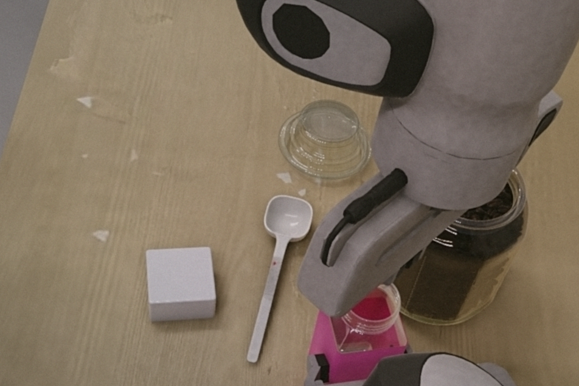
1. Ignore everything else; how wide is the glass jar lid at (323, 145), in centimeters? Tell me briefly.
Roughly 8 centimeters.
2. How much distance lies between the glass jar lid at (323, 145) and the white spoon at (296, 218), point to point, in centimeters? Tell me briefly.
Around 8 centimeters.
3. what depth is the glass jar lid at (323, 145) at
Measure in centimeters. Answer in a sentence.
It's 86 centimeters away.
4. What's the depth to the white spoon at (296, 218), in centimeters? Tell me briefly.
85 centimeters from the camera.
